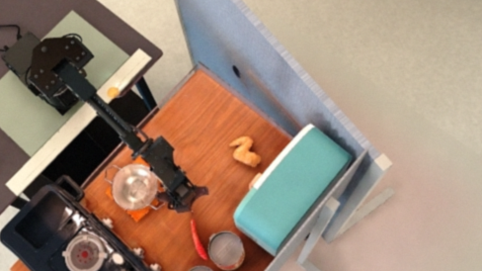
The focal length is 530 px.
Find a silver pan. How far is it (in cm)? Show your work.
Location: (134, 191)
Opposite edges: (110, 189), (157, 185)
Apparent size = √((157 - 110)² + (189 - 185)²) = 47 px
True size ≈ 9.8 cm
Depth = focal length · true size / apparent size = 530 · 9.8 / 47 = 110.5 cm
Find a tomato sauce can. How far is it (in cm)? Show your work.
Location: (227, 244)
Opposite edges: (208, 251), (243, 251)
Apparent size = 243 - 208 = 35 px
True size ≈ 6.6 cm
Depth = focal length · true size / apparent size = 530 · 6.6 / 35 = 99.9 cm
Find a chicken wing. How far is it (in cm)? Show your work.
Location: (245, 140)
Opposite edges: (238, 138), (251, 166)
Apparent size = √((251 - 238)² + (166 - 138)²) = 31 px
True size ≈ 6.7 cm
Depth = focal length · true size / apparent size = 530 · 6.7 / 31 = 114.5 cm
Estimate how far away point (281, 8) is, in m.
2.027
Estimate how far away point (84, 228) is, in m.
1.076
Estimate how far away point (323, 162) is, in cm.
95.6
